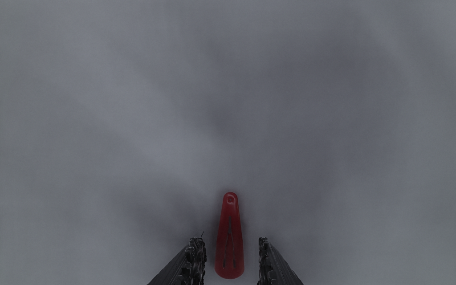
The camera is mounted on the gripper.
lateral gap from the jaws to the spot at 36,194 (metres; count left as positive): 0.082
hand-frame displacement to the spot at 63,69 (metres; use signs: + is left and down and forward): 0.058, -0.069, 0.007
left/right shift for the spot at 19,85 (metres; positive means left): 0.076
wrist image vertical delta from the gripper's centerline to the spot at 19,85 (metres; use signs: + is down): -0.064
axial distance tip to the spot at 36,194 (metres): 0.008
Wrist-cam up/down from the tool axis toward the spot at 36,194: up
